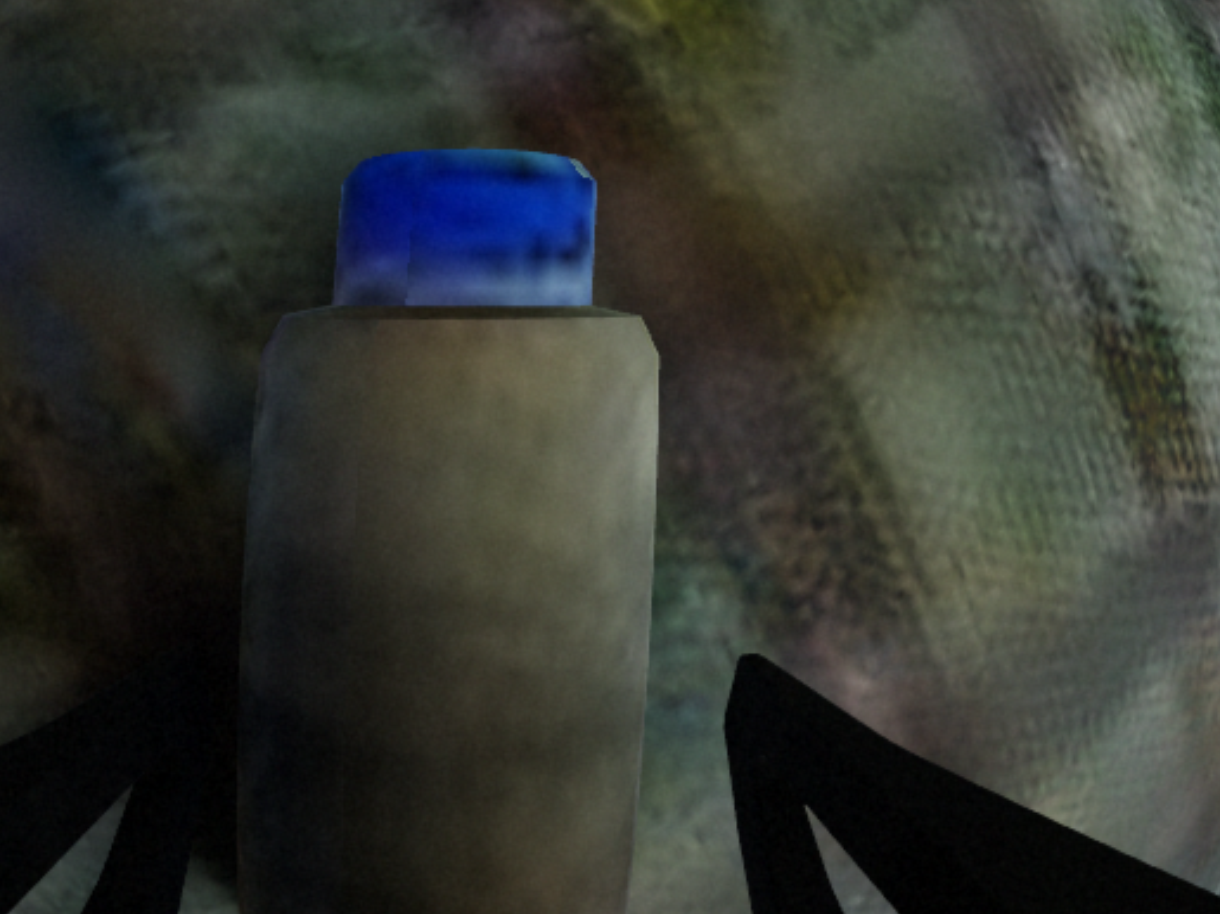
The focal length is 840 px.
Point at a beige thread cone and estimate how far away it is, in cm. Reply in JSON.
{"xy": [470, 822], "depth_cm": 8.4}
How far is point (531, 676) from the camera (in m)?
0.086
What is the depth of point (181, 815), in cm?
9.8
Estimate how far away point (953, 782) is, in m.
0.067
